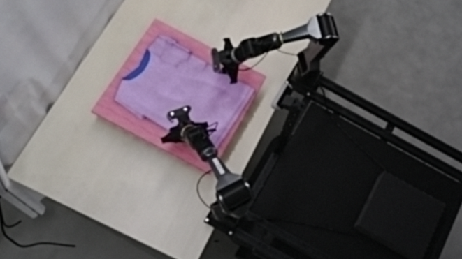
Would the box make it through a 0.16 m-wide passage?
=> No.
Report the depth value at the box. Roughly is fine. Tell me briefly.
=> 2.3 m.
